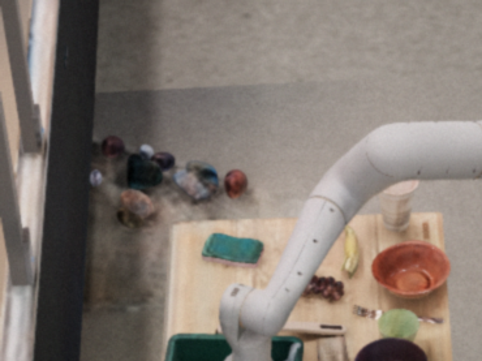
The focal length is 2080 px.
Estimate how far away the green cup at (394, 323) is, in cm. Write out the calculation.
True size: about 8.4 cm
Endpoints: (377, 321), (419, 327)
Size in the image = sqrt((419 - 377)^2 + (327 - 321)^2) = 42 px
Distance from the camera = focal length * true size / size in the image = 2080 * 8.4 / 42 = 416.0 cm
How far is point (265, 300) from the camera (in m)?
3.783
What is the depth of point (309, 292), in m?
4.342
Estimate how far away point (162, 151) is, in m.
5.372
